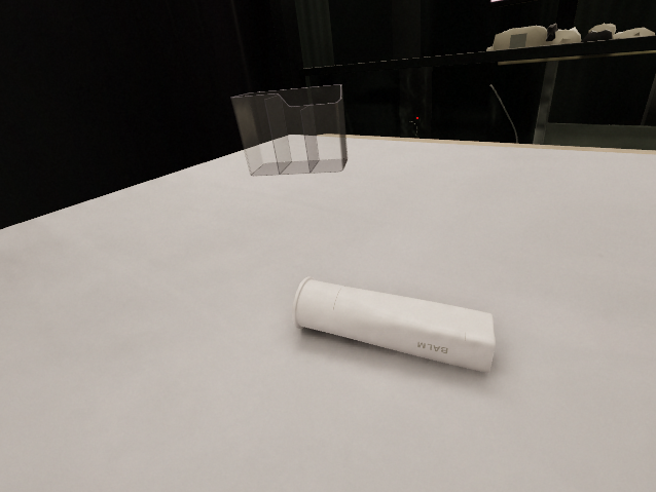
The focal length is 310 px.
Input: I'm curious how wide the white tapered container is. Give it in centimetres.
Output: 2.4 centimeters.
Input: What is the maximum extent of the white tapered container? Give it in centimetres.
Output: 8.8 centimeters.
